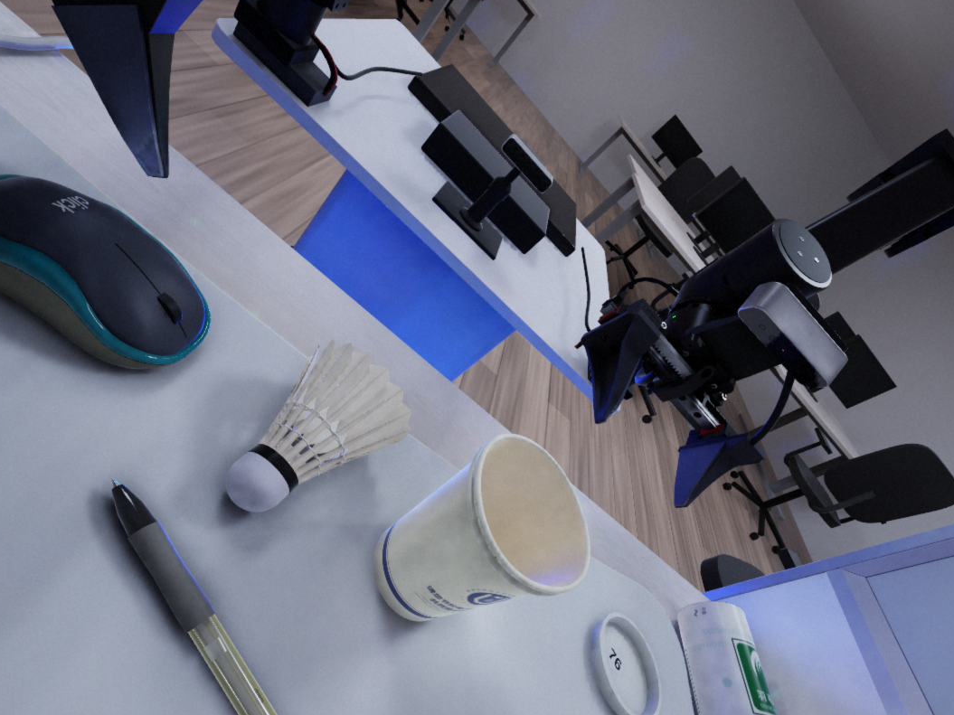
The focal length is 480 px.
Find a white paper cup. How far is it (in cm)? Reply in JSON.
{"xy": [533, 540], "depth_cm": 24.0}
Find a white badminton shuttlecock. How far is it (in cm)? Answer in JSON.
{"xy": [325, 392], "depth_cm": 22.1}
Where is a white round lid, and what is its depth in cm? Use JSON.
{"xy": [620, 653], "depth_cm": 33.6}
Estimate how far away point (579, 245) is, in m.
1.081
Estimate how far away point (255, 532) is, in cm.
20.9
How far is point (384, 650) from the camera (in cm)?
22.1
